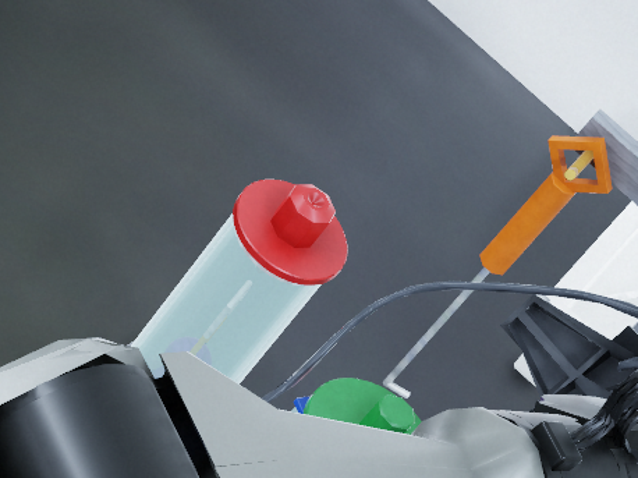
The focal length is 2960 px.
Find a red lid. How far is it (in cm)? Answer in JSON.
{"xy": [296, 243], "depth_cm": 134.9}
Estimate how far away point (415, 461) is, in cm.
92.2
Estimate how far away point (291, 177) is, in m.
1.61
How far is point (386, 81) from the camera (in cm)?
169.7
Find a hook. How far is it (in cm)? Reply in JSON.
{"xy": [503, 243], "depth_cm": 134.5}
